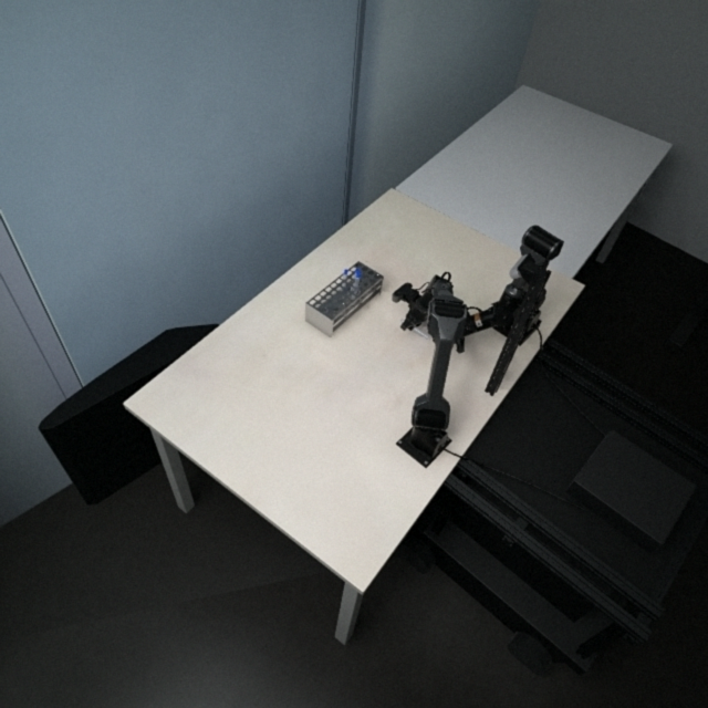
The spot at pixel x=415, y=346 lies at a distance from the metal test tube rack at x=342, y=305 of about 0.29 metres.
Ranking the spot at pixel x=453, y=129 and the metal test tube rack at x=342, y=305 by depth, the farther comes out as the spot at pixel x=453, y=129.
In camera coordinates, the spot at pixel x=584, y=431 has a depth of 1.81 metres.
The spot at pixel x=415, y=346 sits 1.94 metres from the camera.
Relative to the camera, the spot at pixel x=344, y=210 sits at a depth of 2.81 metres.
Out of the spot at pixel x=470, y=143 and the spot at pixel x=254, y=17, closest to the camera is the spot at pixel x=254, y=17.
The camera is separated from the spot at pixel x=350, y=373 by 1.85 metres.
